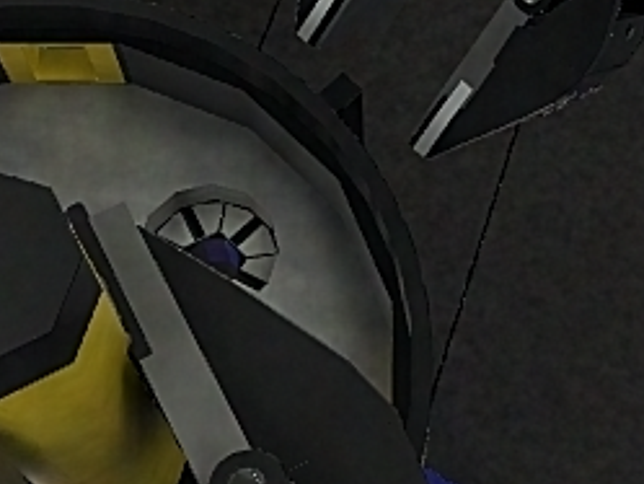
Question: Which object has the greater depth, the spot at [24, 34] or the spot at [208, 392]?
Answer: spot at [24, 34]

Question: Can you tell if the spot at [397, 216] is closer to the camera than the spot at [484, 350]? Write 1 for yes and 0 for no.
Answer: 1

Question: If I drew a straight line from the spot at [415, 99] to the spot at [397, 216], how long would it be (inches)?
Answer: 7.2

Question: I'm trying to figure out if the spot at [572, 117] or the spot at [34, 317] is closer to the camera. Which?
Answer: spot at [34, 317]

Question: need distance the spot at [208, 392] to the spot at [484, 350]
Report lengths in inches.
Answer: 11.2

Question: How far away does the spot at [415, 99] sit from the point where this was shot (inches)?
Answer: 18.1

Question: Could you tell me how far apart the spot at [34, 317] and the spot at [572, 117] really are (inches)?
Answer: 13.4

